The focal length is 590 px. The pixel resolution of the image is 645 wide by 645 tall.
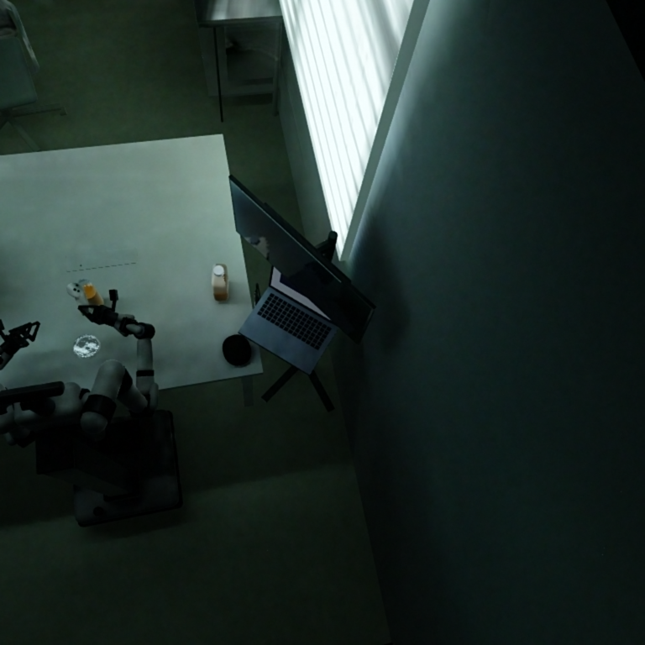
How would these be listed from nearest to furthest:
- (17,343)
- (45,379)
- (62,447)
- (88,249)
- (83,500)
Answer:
(62,447) < (17,343) < (45,379) < (88,249) < (83,500)

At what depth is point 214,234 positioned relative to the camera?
2.665 meters

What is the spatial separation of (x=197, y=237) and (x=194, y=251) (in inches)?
2.87

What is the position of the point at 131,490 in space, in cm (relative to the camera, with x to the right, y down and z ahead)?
(-86.6, 76.0, 268.3)

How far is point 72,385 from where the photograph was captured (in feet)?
6.077

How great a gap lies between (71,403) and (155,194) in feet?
3.979

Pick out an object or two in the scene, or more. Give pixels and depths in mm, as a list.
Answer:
- clear petri dish (88, 348): 2400 mm
- black rounded disc (239, 350): 2456 mm

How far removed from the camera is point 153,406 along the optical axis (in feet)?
7.075

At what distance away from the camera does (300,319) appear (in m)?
2.416

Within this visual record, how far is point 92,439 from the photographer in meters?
2.090

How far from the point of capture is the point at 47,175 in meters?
2.685

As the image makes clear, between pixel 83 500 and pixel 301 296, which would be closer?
pixel 301 296

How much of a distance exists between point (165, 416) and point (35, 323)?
0.876 meters

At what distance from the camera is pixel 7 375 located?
2352 millimetres

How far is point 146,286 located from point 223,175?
2.144ft

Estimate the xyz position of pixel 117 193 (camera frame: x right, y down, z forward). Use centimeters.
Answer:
(-93.0, -58.6, 268.9)

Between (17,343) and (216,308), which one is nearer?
(17,343)

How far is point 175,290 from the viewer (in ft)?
8.374
